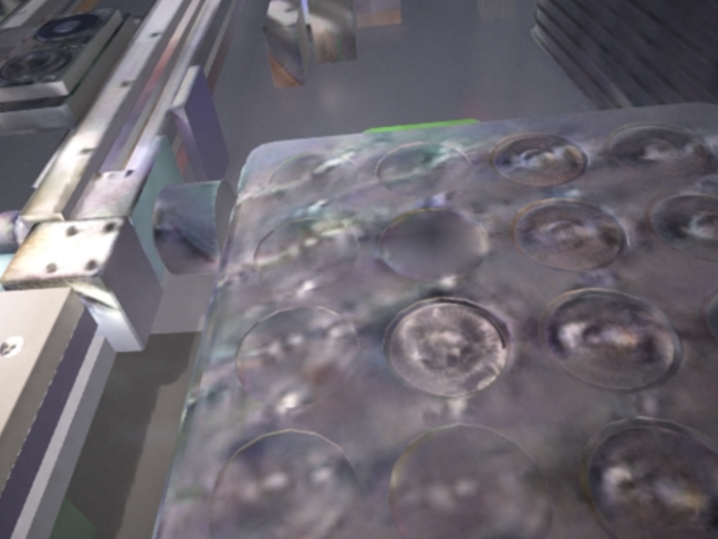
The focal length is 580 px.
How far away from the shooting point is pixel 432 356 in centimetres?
22.4

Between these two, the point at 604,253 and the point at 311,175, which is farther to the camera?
the point at 311,175

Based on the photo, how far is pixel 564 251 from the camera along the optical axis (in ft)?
0.84

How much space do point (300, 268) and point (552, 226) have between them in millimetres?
117

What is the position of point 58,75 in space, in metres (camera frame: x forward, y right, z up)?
(0.369, -0.197, 0.127)

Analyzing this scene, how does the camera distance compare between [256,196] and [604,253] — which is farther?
[256,196]

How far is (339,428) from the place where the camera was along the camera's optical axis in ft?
0.67

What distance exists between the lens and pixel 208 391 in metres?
0.22

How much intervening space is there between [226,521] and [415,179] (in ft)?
0.63

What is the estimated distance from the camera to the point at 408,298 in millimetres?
246

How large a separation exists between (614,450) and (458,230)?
0.12 m

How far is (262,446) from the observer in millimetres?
204

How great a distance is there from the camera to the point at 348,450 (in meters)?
0.20

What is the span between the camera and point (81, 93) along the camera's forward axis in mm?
379

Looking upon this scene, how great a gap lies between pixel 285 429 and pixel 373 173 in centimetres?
15.6

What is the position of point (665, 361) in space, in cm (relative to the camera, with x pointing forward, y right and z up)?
(21.3, 11.0, -3.3)

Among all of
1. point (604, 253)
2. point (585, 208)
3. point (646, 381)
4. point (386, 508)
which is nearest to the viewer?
point (386, 508)
